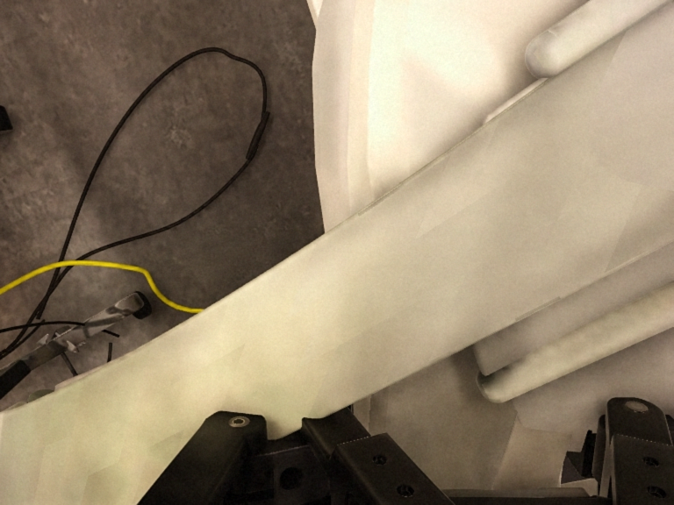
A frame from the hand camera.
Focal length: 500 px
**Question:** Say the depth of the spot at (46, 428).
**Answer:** 133 mm

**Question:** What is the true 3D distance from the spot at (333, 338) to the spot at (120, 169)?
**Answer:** 1049 mm

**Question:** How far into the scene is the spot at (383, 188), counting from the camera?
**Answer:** 112 mm

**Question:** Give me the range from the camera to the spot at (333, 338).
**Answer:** 111 mm

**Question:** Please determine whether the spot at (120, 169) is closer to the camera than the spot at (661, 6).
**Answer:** No

